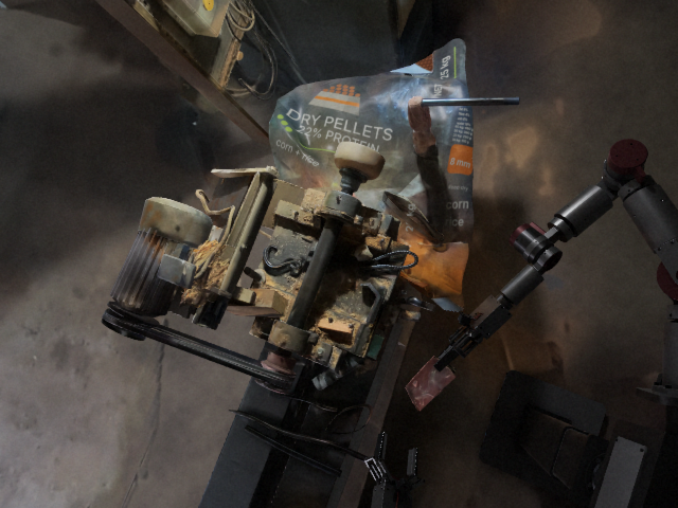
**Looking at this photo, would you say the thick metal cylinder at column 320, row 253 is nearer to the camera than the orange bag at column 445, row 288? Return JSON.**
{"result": true}

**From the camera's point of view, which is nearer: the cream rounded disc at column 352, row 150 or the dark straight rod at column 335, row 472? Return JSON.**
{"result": "cream rounded disc"}

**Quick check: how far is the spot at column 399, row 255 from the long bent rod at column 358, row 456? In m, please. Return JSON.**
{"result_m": 0.62}

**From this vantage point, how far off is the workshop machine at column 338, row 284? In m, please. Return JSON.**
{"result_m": 1.42}

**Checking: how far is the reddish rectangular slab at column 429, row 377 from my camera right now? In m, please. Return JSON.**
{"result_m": 1.28}

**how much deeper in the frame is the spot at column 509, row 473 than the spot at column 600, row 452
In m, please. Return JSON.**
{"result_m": 0.98}

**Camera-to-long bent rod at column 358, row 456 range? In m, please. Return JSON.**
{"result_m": 1.56}

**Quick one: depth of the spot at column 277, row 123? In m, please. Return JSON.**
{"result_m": 1.68}

